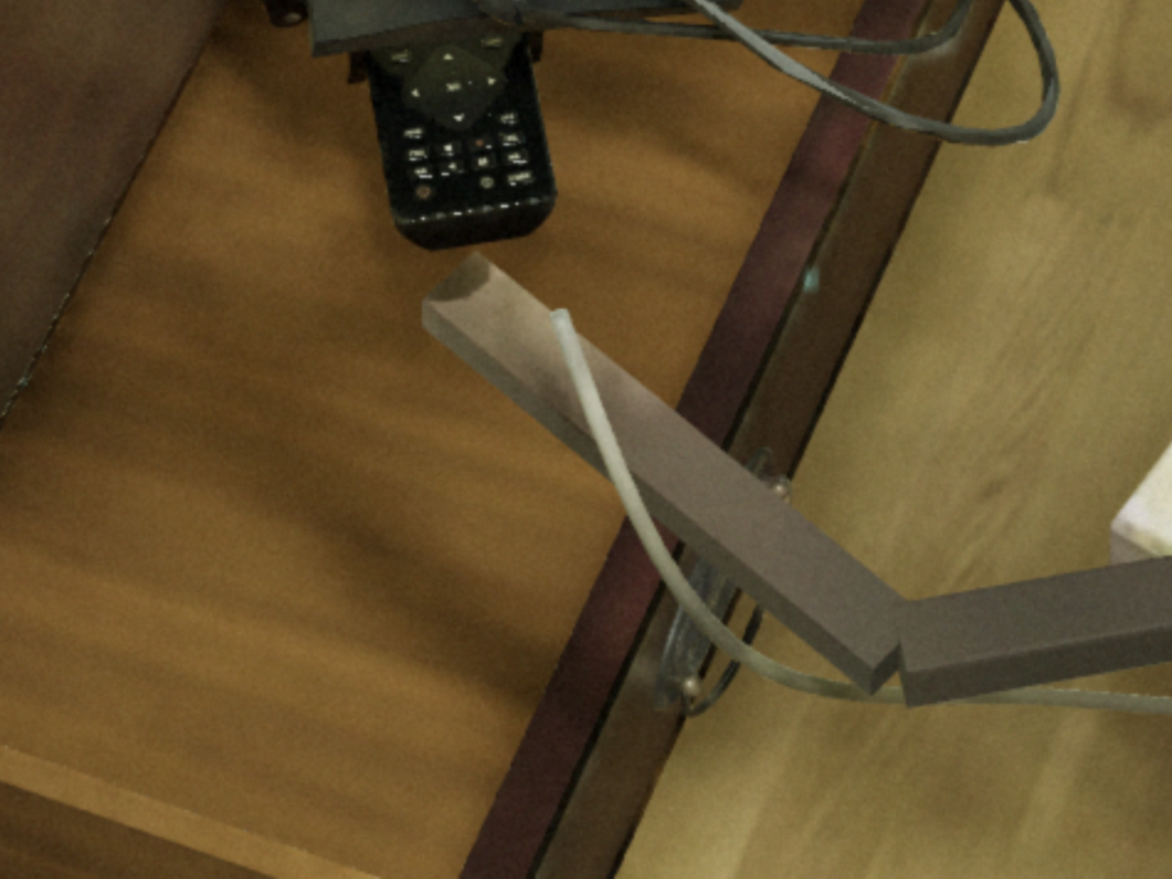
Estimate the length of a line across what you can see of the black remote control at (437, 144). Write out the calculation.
Actual size: about 5.5 cm
Edge pixels: (380, 154), (544, 126)
Apparent size = sqrt((544 - 380)^2 + (154 - 126)^2) = 166 px
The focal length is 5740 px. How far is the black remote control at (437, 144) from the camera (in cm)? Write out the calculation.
Depth = focal length * actual size / apparent size = 5740 * 5.5 / 166 = 190.2 cm
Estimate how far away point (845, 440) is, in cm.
280.5
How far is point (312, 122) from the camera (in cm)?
209.1
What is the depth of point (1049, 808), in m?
2.675
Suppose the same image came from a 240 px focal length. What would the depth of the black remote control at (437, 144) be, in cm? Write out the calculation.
Depth = focal length * actual size / apparent size = 240 * 5.5 / 166 = 8.0 cm
